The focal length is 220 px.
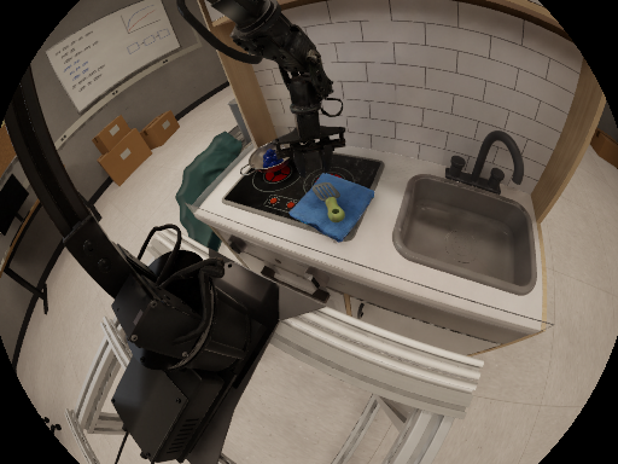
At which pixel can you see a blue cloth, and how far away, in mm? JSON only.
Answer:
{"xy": [351, 193], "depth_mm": 353}

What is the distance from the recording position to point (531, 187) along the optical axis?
0.272 metres

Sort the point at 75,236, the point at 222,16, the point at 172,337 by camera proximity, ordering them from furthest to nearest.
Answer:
the point at 222,16, the point at 172,337, the point at 75,236

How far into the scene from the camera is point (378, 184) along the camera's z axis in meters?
0.369

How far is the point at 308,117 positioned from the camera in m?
0.250

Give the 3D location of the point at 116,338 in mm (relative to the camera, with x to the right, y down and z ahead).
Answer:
(-298, 166, 229)

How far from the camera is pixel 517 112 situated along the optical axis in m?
0.205

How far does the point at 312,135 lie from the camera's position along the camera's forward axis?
0.272m

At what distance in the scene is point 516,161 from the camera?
19.7 cm

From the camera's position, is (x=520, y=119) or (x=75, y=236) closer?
(x=75, y=236)

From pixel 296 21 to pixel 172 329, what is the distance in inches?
17.61

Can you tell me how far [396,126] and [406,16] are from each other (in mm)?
203

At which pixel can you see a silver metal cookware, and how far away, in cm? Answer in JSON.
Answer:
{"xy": [254, 158], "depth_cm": 45.0}

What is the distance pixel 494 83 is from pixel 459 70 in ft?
0.192

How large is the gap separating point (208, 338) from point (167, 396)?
0.083m

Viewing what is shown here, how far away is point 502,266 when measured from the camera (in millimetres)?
280

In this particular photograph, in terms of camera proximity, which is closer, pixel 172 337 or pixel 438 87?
pixel 172 337

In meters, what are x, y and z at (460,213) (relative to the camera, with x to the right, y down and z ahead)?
(0.284, -0.035, 0.355)

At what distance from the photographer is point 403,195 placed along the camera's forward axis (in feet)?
1.129
